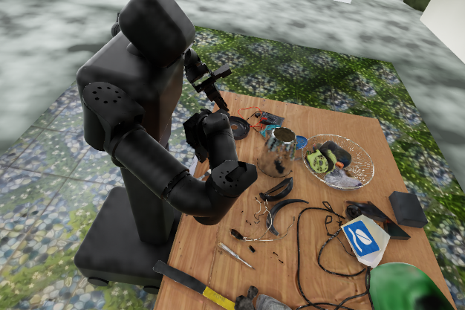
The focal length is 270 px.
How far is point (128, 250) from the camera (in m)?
1.29
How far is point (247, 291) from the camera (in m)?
0.81
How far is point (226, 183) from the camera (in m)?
0.54
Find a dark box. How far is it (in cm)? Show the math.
Location: (409, 205)
Opposite edges: (394, 215), (420, 204)
Apparent size = sqrt((420 - 394)^2 + (215 - 204)^2) = 28 px
True size ≈ 11.6 cm
Depth = focal length * true size / apparent size = 270 * 11.6 / 28 = 111.9 cm
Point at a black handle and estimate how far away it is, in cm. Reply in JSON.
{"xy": [290, 181], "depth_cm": 112.8}
